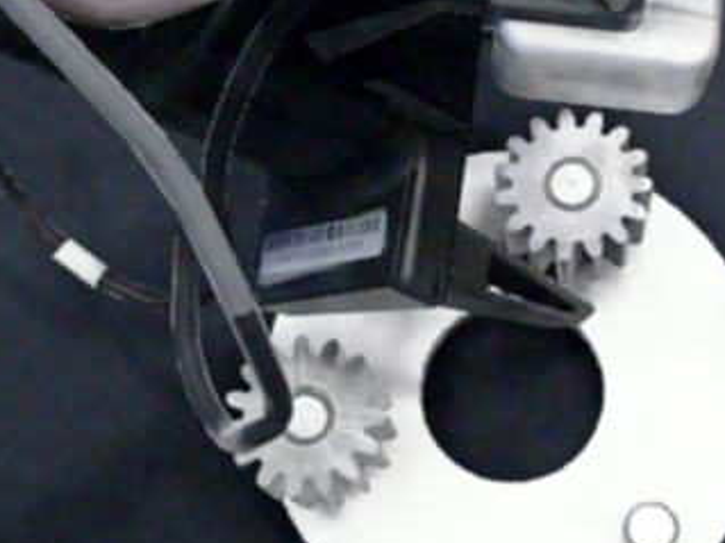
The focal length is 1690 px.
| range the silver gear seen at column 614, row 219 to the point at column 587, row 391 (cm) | 5.2 |
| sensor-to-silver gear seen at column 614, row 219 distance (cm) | 43.7 |
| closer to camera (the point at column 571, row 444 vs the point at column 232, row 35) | point at column 232, row 35 |
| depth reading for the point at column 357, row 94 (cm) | 35.3 |
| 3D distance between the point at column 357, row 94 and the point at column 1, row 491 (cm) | 18.3 |
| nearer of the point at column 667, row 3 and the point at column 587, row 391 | point at column 667, row 3 |
